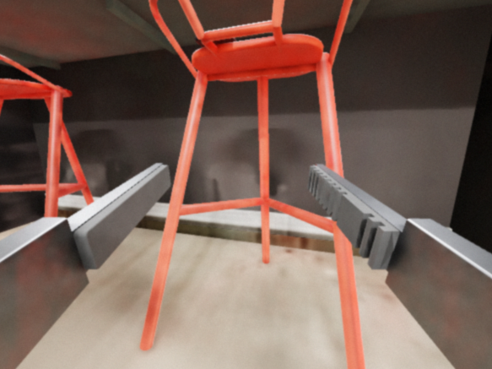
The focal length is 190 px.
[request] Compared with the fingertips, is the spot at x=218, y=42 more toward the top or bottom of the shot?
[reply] The spot at x=218, y=42 is closer to the top edge than the fingertips.
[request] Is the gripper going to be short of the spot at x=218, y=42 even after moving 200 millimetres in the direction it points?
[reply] yep
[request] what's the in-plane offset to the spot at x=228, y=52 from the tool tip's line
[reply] 27 millimetres to the left and 141 millimetres up.
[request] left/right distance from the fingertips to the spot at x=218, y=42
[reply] Something like 48 millimetres to the left.
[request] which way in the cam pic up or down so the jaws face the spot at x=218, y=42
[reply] Move up in the image.
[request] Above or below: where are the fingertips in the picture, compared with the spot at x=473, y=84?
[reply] In the picture, the fingertips are below the spot at x=473, y=84.
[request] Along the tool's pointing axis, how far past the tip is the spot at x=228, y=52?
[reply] Around 385 millimetres to go.
